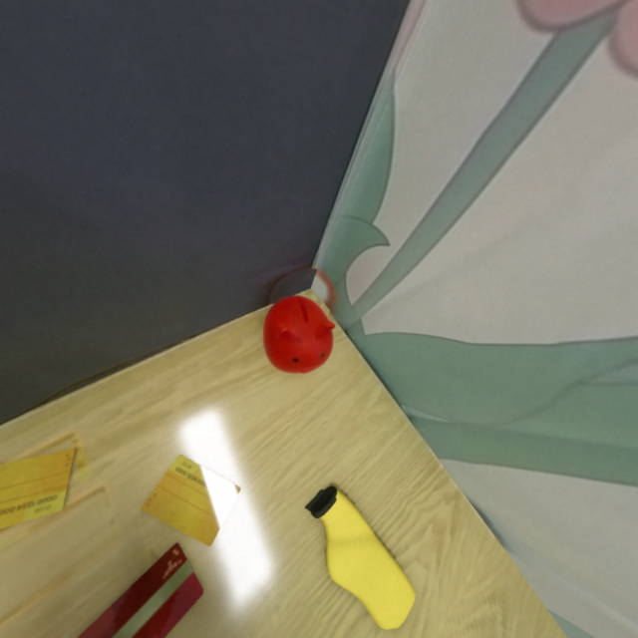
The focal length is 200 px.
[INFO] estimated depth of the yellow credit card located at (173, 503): 227 millimetres
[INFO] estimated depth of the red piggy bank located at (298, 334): 257 millimetres
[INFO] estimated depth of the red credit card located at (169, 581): 204 millimetres
